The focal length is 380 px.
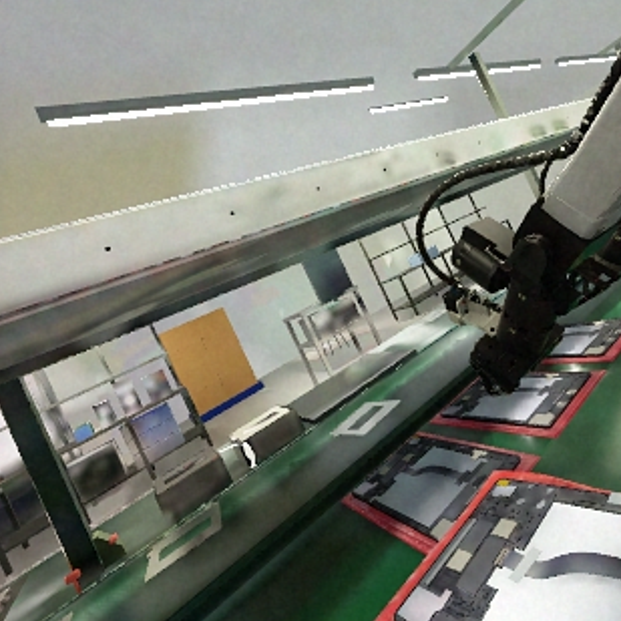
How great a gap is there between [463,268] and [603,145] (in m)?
0.20

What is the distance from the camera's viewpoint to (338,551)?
0.59 metres

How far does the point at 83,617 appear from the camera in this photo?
2.710ft

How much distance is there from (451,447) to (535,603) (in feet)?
1.31

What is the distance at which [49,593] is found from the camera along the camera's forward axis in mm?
996

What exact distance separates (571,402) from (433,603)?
426mm

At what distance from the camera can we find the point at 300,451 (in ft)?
3.30

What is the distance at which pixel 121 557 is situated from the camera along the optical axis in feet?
3.17

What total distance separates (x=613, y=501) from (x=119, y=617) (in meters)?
0.77

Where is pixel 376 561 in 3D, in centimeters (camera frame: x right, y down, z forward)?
(10.2, 31.0, 52.8)

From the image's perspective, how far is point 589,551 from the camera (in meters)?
0.26

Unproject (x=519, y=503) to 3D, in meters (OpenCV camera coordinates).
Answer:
(0.199, 0.170, 0.341)

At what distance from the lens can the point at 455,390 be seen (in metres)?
0.83

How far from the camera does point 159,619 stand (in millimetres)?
680

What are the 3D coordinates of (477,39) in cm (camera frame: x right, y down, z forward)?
(83.2, -133.3, 153.8)

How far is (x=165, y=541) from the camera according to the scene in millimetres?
935

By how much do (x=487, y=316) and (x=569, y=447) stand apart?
8.78 inches
